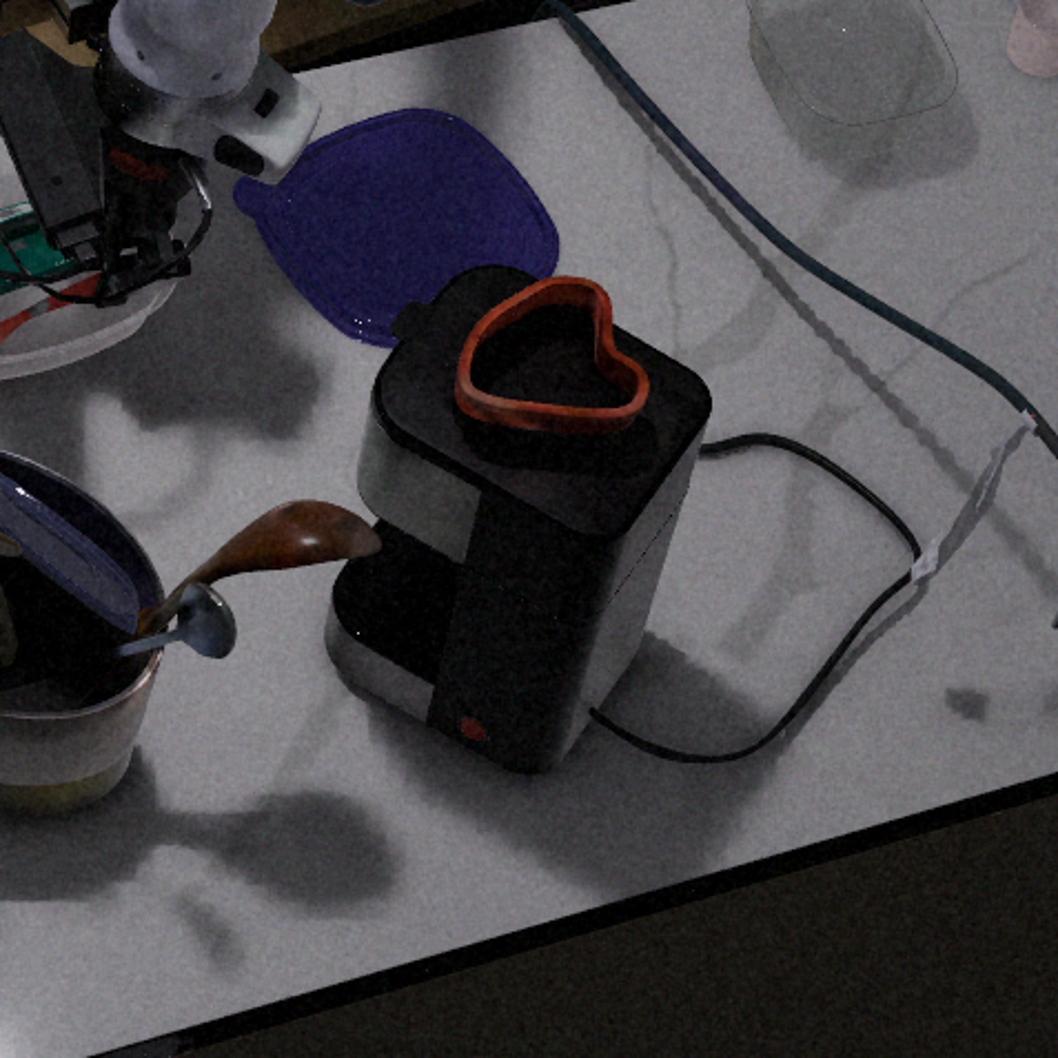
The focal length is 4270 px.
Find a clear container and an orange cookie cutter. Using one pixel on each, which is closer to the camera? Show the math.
Clear container: at (875, 65), depth ≈ 288.3 cm
Orange cookie cutter: at (624, 380), depth ≈ 234.8 cm
Depths: 234.8 < 288.3
Closer to the camera: orange cookie cutter
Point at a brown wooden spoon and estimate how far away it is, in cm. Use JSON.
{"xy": [296, 526], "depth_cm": 231.1}
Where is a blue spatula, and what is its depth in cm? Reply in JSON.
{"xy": [60, 560], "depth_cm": 236.9}
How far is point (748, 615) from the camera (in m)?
2.605
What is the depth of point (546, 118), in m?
2.816
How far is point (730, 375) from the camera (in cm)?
271.2
